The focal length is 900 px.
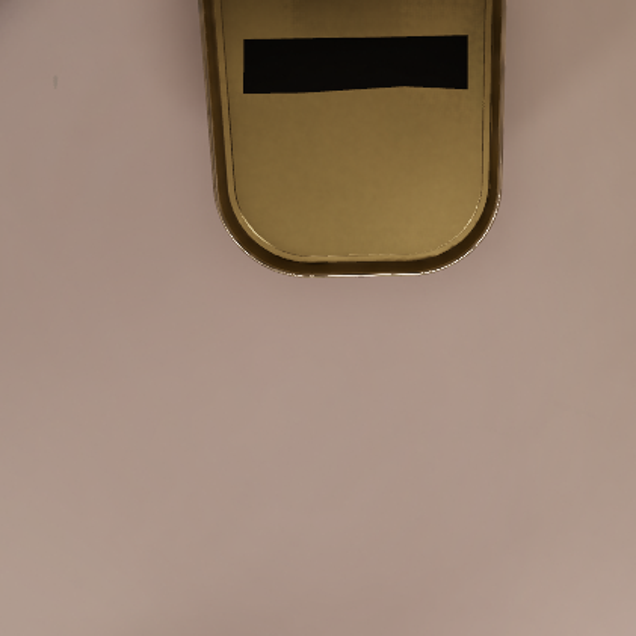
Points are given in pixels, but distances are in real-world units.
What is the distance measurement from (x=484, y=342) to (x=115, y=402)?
0.100 m

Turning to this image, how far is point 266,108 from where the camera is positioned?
17.1 cm

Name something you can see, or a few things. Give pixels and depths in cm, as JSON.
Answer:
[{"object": "food tin", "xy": [384, 74], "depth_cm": 16.7}]

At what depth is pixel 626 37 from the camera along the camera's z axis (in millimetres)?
206

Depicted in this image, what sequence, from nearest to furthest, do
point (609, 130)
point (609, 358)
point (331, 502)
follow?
point (609, 130) < point (609, 358) < point (331, 502)

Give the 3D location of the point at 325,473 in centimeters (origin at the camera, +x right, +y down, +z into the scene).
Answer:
(0.3, 4.3, 25.3)

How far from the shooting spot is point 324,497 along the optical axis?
0.838ft

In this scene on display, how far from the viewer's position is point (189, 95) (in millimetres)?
218

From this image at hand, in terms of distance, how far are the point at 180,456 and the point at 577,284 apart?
0.118m

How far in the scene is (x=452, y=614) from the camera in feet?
0.877

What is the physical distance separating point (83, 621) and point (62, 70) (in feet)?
0.518

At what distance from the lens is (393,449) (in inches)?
9.79

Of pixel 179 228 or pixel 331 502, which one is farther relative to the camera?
pixel 331 502

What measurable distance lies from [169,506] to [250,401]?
1.59 inches

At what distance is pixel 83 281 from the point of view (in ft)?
0.777

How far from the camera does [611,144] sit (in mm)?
215

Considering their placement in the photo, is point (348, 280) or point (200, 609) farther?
point (200, 609)

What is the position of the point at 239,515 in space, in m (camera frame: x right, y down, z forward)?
(-0.022, 0.056, 0.259)
